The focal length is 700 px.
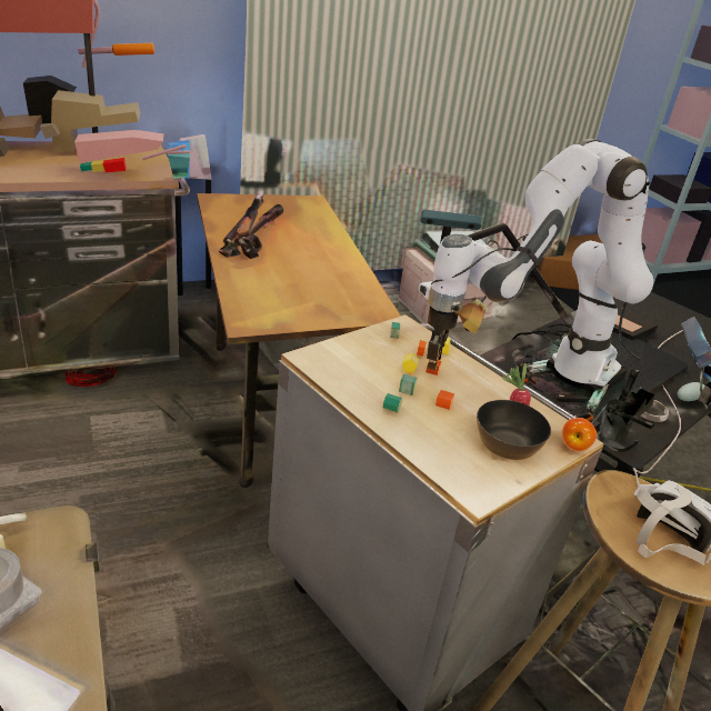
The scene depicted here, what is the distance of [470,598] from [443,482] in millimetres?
311

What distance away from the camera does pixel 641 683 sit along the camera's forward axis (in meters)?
1.600

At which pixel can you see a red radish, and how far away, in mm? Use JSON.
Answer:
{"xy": [517, 393], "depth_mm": 1720}

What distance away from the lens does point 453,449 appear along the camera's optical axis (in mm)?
1591

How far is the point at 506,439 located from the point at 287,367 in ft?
1.937

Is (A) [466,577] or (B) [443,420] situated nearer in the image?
(A) [466,577]

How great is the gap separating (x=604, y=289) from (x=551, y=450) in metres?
0.552

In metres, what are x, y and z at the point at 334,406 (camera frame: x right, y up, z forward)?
(-0.050, -0.124, 1.710)

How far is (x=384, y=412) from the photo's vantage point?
5.510 feet

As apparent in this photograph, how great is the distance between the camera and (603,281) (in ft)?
6.263

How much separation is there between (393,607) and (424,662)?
147mm

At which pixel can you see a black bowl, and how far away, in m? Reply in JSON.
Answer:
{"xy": [499, 434], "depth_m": 1.650}

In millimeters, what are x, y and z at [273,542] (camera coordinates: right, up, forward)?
(-256, -587, 2189)

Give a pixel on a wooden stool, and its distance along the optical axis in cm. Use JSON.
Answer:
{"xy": [682, 573], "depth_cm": 150.2}

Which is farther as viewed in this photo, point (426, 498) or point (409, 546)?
point (409, 546)

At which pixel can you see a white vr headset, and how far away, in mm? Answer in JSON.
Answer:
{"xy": [672, 513], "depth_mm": 1579}

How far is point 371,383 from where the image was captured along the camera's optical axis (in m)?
1.777

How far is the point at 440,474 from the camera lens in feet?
4.962

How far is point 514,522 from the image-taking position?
154.7 centimetres

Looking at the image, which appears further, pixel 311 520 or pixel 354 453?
pixel 311 520

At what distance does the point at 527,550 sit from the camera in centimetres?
168.9

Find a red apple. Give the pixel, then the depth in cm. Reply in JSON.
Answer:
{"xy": [583, 430], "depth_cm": 159.1}
